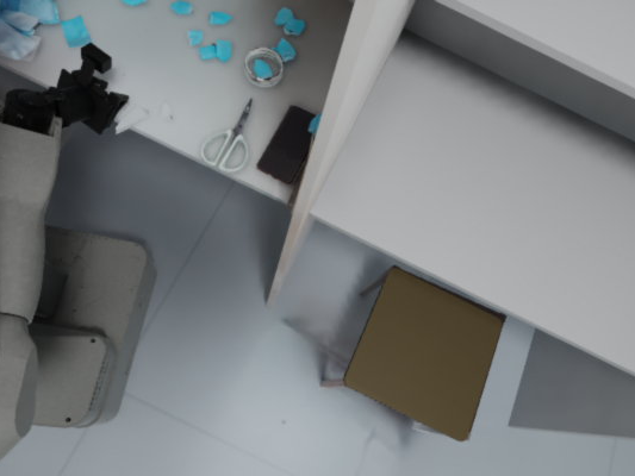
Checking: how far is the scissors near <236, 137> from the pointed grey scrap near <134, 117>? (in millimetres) 208mm
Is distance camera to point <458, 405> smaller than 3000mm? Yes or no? yes
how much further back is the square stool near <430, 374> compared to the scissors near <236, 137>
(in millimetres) 289mm
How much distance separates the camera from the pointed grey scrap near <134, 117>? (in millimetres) 971mm
